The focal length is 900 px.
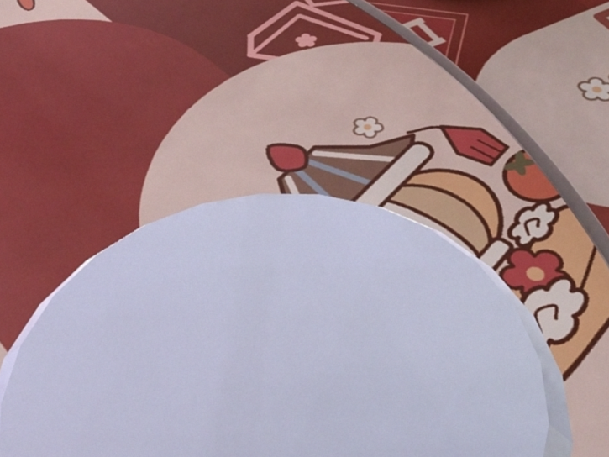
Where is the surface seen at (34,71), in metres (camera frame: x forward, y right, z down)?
(0.324, -0.097, -0.056)

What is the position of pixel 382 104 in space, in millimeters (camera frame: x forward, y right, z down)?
(309, 26, -42)

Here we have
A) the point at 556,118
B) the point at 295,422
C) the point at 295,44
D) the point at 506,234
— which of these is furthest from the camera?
the point at 556,118

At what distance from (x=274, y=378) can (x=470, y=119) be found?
264 mm

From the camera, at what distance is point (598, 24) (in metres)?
0.421

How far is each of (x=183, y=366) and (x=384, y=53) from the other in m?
0.287

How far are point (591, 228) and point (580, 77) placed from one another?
0.142 m

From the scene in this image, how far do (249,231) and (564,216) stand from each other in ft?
0.766

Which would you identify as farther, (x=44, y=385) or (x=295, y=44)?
(x=295, y=44)

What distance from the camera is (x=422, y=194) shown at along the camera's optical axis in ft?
0.927

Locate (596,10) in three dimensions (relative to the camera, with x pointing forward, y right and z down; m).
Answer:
(0.428, 0.135, -0.101)

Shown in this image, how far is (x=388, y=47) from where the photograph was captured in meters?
0.328

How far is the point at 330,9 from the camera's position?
0.343m

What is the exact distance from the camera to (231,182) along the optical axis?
287 mm

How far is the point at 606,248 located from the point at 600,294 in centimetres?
1.9

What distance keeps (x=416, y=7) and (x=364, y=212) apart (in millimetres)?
392

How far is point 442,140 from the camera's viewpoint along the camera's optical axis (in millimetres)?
297

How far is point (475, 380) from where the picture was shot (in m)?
0.049

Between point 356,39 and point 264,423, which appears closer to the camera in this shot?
point 264,423

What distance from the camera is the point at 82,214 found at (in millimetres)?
280

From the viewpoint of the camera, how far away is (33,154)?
0.297 meters

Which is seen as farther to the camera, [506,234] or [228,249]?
[506,234]

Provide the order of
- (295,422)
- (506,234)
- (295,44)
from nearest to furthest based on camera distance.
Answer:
(295,422) < (506,234) < (295,44)
